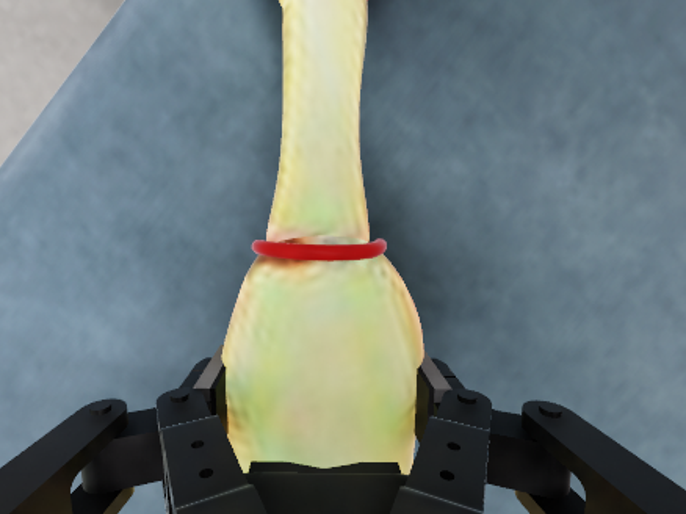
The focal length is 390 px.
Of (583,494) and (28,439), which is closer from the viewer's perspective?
(28,439)

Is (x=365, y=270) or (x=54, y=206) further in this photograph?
(x=54, y=206)

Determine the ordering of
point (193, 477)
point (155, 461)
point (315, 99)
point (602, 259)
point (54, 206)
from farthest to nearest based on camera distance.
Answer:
point (602, 259)
point (54, 206)
point (315, 99)
point (155, 461)
point (193, 477)

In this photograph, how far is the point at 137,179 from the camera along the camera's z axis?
164mm

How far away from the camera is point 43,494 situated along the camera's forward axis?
6.8cm

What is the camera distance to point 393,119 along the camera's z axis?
0.17 metres

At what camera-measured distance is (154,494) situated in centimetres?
18.8

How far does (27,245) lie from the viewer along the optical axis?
16.5cm

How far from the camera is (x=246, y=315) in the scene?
0.393 ft

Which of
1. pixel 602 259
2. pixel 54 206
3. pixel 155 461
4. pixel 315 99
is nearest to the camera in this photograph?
pixel 155 461

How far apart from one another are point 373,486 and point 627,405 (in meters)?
0.18

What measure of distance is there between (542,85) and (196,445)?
0.18 m

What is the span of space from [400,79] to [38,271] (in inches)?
7.16

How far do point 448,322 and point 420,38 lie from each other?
122 mm

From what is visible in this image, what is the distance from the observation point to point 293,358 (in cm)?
11.1

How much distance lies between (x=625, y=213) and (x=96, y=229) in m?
0.23

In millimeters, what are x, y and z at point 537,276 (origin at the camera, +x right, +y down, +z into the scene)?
(86, 9, 185)

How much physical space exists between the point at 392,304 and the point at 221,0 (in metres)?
0.14

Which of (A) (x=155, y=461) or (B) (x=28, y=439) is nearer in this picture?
(A) (x=155, y=461)

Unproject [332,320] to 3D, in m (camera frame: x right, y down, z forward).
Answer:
(-0.004, 0.019, 0.115)

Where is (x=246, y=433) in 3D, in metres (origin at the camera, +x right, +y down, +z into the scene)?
(-0.030, 0.054, 0.116)

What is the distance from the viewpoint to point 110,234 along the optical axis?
0.17 metres

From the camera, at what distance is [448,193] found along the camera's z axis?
0.18 metres
